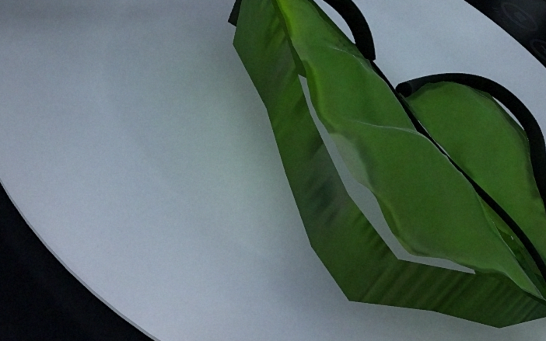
the spot at pixel (x=496, y=176) to the spot at pixel (x=488, y=41) straight line (centimeters) = 12
3D distance between the spot at pixel (x=471, y=170) and the spot at pixel (x=457, y=96) (centimeters) = 5
nearest to cam (the spot at pixel (x=96, y=323)|the spot at pixel (x=471, y=170)) = spot at pixel (x=96, y=323)
closer one (the spot at pixel (x=488, y=41), the spot at pixel (x=496, y=176)) = spot at pixel (x=496, y=176)
the spot at pixel (x=457, y=96) observed depth (centimeters) = 28
